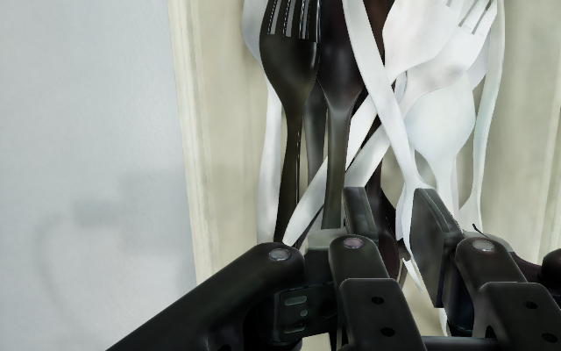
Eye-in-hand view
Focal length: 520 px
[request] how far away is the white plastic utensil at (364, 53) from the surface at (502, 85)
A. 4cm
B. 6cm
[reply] B
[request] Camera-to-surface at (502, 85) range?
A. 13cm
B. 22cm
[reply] B
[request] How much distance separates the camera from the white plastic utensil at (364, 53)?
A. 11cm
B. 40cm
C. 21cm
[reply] C
